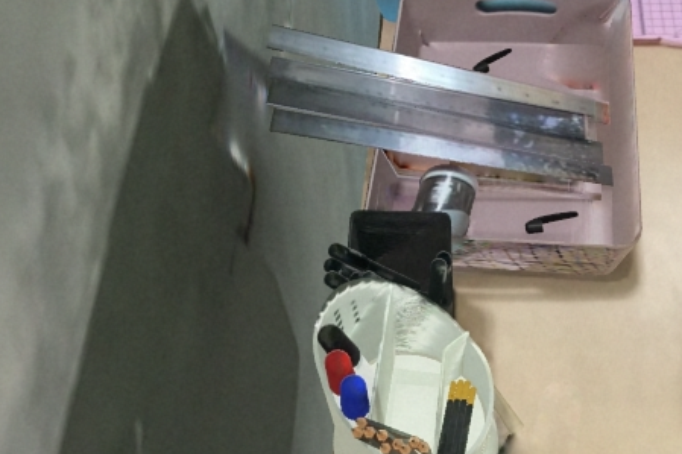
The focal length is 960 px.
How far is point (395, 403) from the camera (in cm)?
74.4
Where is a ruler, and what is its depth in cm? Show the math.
Location: (457, 99)
Edge pixels: (268, 68), (595, 128)
Size in pixels = √((595 − 268)² + (128 − 68)²) = 332 px
Real size ≈ 30.5 cm
Distance = focal length × real size ÷ size in pixels = 960 × 30.5 ÷ 332 = 88.2 cm
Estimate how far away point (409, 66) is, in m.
0.89
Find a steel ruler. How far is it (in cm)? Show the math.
Location: (353, 55)
Edge pixels: (269, 35), (608, 114)
Size in pixels = √((608 − 269)² + (114 − 35)²) = 348 px
Real size ≈ 32.8 cm
Distance = focal length × real size ÷ size in pixels = 960 × 32.8 ÷ 348 = 90.5 cm
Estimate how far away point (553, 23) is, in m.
0.96
